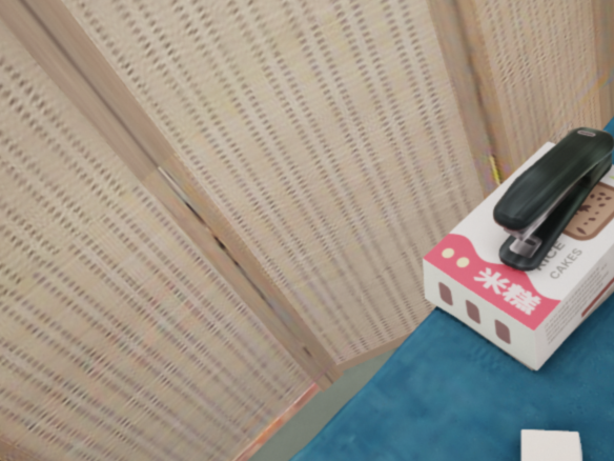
Could you work out the distance between the surface at <595, 157> and the black stapler at <538, 204>? Use a full sentence. Answer: In the real scene, the surface at <595, 157> and the black stapler at <538, 204> are separated by 68 millimetres, point to point.
what depth is the black stapler at <538, 204> at
Use a full sentence. Answer: The black stapler at <538, 204> sits 417 millimetres from the camera.
What's the distance to the surface at <531, 335> from the camera position? Use a full sentence. Answer: In this image, the depth of the surface at <531, 335> is roughly 412 millimetres.
How far into the scene is the surface at <536, 329>, counting from the camera? Use a full sentence. Answer: The z-distance from the camera to the surface at <536, 329> is 408 millimetres.
How far into the scene is the surface at <567, 137>, counting from the camera? Use a full sentence. Answer: The surface at <567, 137> appears at a camera distance of 454 millimetres.
